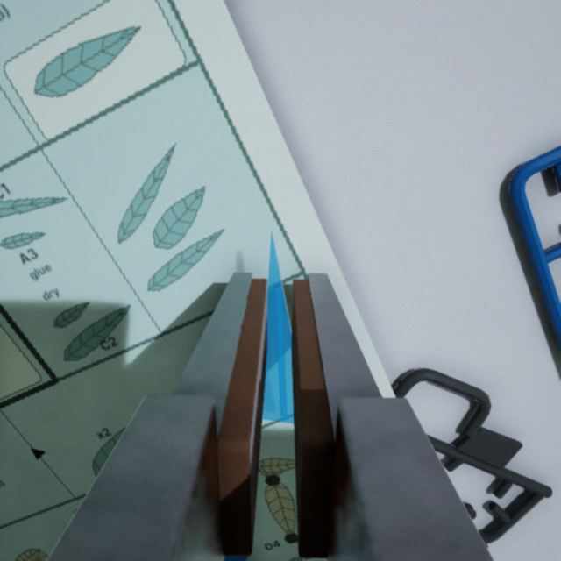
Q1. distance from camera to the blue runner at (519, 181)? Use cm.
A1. That's 9.2 centimetres.

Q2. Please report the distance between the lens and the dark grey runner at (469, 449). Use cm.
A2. The camera is 11.8 centimetres from the dark grey runner at (469, 449).

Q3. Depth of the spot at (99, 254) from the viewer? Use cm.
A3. Around 9.6 centimetres.

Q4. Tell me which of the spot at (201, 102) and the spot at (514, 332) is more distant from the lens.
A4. The spot at (514, 332) is more distant.

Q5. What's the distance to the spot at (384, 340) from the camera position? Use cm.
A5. About 11.0 centimetres from the camera.

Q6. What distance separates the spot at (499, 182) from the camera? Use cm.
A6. I'd say 9.6 centimetres.

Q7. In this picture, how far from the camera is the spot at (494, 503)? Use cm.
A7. About 12.6 centimetres.

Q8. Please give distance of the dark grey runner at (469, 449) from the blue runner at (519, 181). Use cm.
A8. Best guess: 7.3 centimetres.

